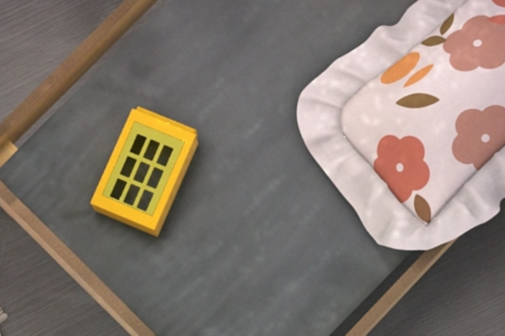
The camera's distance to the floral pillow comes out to six feet.
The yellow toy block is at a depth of six feet.
